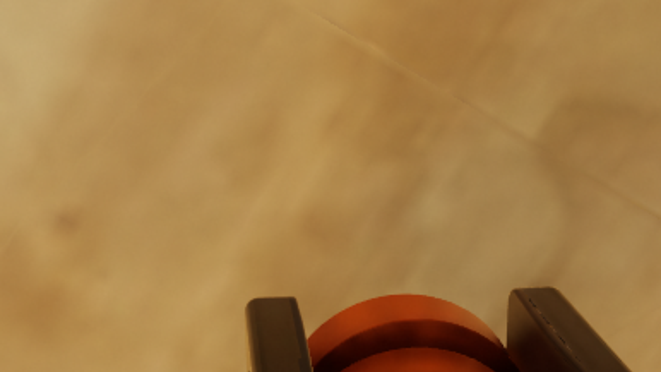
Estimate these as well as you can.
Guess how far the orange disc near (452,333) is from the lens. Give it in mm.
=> It's about 160 mm away.
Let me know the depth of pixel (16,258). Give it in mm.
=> 206 mm, roughly.
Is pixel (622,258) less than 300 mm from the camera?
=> yes
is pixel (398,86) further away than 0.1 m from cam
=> yes
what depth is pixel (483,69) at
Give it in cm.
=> Approximately 20.8 cm.
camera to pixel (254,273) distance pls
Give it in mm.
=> Around 213 mm.
